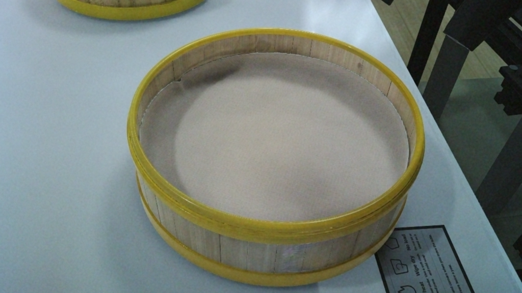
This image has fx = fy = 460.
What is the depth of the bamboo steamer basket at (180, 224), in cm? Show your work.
Real size: about 18.8 cm
Edges: (131, 156), (423, 156)
Apparent size = 423 - 131 = 292 px
Depth = focal length * real size / apparent size = 460 * 18.8 / 292 = 29.6 cm
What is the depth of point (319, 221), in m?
0.258
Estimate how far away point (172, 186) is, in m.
0.271
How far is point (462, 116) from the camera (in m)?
1.087
